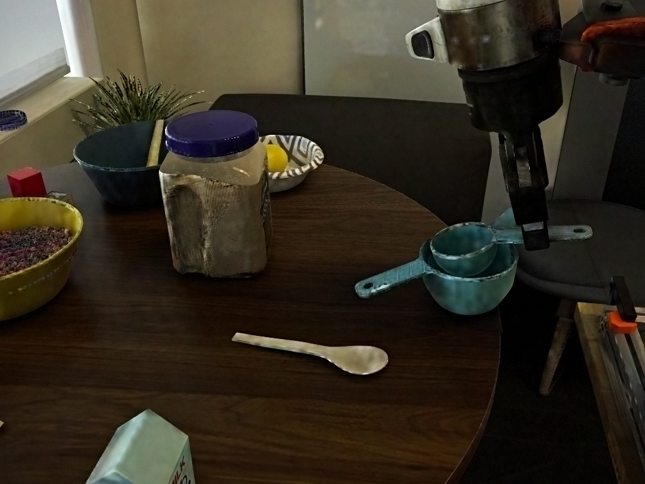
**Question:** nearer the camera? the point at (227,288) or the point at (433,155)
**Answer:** The point at (227,288).

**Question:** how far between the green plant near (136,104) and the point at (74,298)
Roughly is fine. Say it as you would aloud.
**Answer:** One hundred thirty-one centimetres.

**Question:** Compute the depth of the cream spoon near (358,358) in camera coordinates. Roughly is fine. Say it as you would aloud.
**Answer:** Fifty-six centimetres.

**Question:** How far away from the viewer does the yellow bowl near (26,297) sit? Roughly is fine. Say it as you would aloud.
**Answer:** Sixty-one centimetres.

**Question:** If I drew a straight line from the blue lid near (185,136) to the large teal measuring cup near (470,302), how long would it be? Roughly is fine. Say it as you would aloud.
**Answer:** Thirty-one centimetres.

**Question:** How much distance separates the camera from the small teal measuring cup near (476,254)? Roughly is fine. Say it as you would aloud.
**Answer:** Fifty-eight centimetres.

